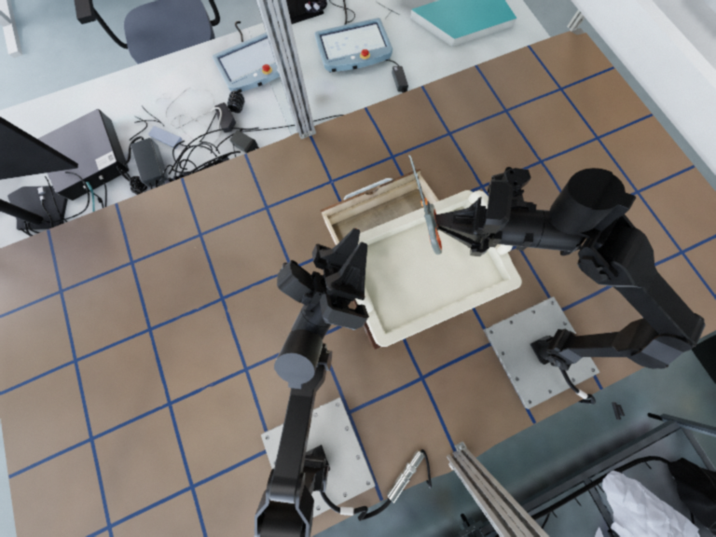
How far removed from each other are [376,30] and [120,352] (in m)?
1.58

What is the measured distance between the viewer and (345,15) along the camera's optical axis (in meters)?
1.28

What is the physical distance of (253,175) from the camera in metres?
1.03

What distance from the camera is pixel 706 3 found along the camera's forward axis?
0.06 m

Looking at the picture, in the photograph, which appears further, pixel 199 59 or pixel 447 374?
pixel 199 59

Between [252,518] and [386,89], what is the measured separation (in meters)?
1.56

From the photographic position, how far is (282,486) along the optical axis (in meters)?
0.41

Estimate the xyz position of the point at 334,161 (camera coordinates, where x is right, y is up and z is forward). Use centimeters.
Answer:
(-8.6, 38.8, 103.8)

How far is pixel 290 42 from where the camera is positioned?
2.441ft

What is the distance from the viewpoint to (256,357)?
0.89m

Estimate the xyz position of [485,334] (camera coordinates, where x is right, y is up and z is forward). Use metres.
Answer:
(0.398, -0.206, 0.894)

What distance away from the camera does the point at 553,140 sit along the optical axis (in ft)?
3.44

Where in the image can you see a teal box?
(475, 16)

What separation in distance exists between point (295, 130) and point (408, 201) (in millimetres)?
615

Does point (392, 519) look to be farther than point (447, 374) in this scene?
Yes

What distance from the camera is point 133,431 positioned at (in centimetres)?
84.2

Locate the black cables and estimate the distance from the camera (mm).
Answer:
(222, 157), 1054 mm

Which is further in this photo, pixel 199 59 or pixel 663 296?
pixel 199 59

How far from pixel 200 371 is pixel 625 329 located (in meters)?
1.07
